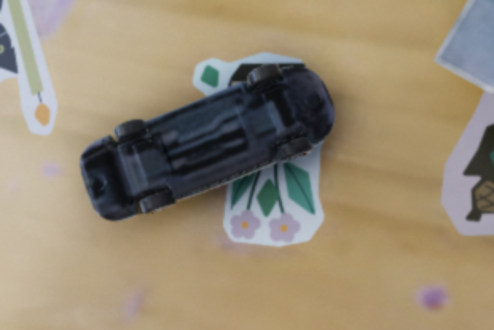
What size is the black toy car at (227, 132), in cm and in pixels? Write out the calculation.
True size ≈ 7.4 cm
Opposite edges: (86, 191), (327, 92)
Apparent size = √((327 − 86)² + (191 − 92)²) = 261 px
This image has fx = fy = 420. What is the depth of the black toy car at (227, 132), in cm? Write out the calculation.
Distance = focal length × true size / apparent size = 420 × 7.4 / 261 = 11.9 cm
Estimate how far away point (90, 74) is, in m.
0.149
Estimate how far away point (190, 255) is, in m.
0.137
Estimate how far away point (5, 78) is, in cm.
15.6
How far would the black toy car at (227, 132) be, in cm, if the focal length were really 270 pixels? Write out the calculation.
Distance = focal length × true size / apparent size = 270 × 7.4 / 261 = 7.7 cm
